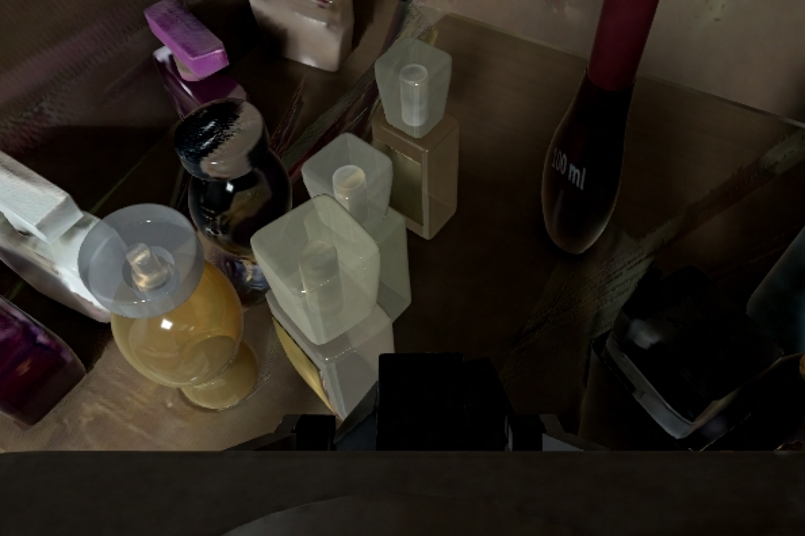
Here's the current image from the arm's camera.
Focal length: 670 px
[INFO] the point at 614,52 depth along approach from the fingertips (centimeters): 10.5
[INFO] the point at 771,313 depth along approach from the fingertips (centimeters): 16.7
[INFO] the point at 705,330 depth along approach from the fingertips (centimeters): 3.7
[INFO] lateral gap from the jaws to the point at 771,313 (centimeters): right by 19.0
[INFO] the point at 614,52 side relative to gripper (left/right): right
[INFO] left or right from the fingertips to the point at 705,330: right
